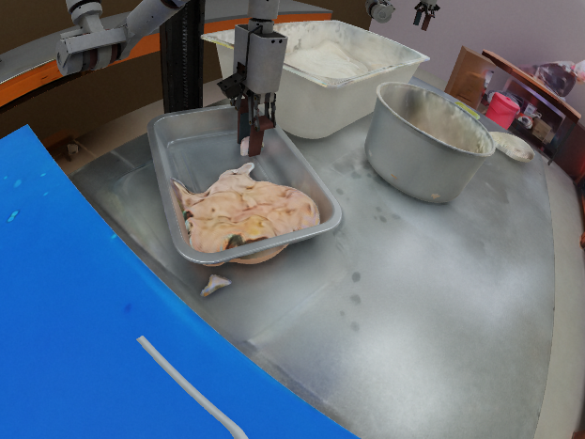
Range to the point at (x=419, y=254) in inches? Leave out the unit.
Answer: 16.6
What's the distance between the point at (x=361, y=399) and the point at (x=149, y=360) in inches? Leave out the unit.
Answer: 8.4
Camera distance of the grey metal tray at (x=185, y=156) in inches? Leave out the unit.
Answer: 18.5
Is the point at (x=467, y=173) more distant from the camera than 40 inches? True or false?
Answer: false
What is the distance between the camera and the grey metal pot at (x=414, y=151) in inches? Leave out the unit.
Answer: 17.3
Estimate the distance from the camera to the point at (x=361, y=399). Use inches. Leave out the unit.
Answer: 10.8
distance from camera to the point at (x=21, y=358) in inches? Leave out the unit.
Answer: 5.7
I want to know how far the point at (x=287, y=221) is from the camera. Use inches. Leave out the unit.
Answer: 15.2
